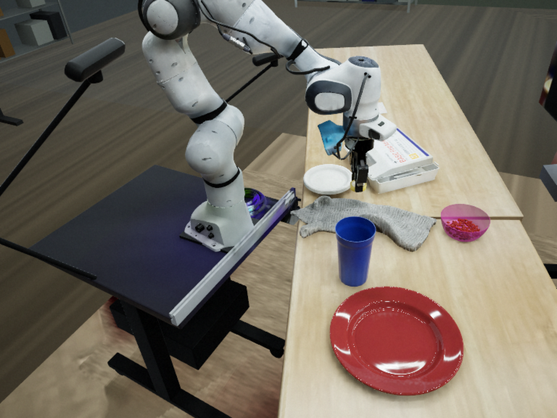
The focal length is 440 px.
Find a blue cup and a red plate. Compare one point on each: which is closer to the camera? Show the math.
Blue cup: pixel (349, 237), depth ≈ 101.6 cm
Red plate: pixel (406, 326), depth ≈ 91.3 cm
Compare the depths: 91.3 < 101.6
Closer to the camera: red plate
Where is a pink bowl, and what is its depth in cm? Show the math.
Pixel: (450, 213)
Edges: (441, 222), (490, 222)
Size in the image = 490 - 441 = 49 px
True size ≈ 12.3 cm
Distance from the camera = focal length * true size / size in the image = 440 * 12.3 / 49 = 110.4 cm
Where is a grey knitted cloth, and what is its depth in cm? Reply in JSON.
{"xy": [323, 210], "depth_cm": 123.6}
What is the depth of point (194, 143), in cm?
107.0
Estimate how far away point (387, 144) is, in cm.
138.9
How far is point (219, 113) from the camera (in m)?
1.14
